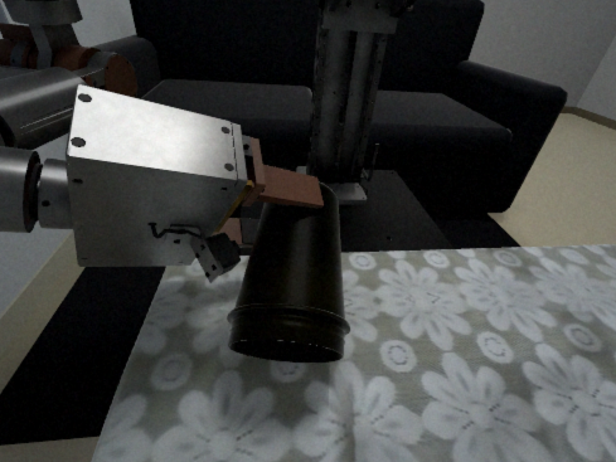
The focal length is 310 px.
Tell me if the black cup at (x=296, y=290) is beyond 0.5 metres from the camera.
No.

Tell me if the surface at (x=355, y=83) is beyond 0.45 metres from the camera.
Yes.

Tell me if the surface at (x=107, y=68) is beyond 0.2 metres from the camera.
Yes.

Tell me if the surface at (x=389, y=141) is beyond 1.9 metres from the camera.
No.

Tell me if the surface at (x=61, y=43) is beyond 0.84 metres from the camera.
No.

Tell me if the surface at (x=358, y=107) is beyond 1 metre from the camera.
No.

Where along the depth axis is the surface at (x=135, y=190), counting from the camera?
0.162 metres.

